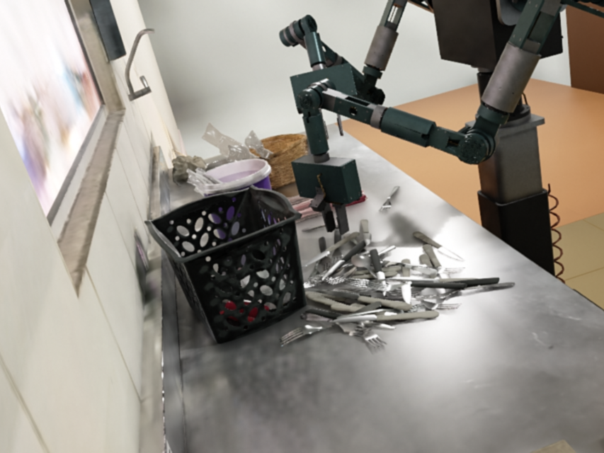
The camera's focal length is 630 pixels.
Question: How distant is the beige handled knife at (x=362, y=299) from the black perforated basket at (x=204, y=284), in cm?
Answer: 28.3

Question: Length of the straight line joining the crumpled clear bags at (x=234, y=150) and the spot at (x=280, y=326), in cm?
Answer: 80.0

Question: Is the beige handled knife at (x=362, y=299) nearer the camera than the crumpled clear bags at (x=234, y=150), or is it the reverse?
Answer: beige handled knife

